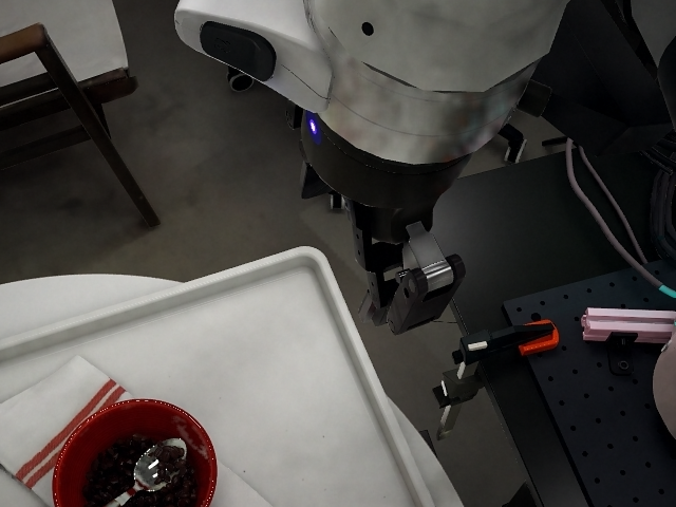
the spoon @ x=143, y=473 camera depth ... 0.95 m
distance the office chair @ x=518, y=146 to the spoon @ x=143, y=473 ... 1.35 m
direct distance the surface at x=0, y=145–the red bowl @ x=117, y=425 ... 1.33 m
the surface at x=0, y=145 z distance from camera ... 2.10 m
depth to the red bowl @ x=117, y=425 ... 0.96 m
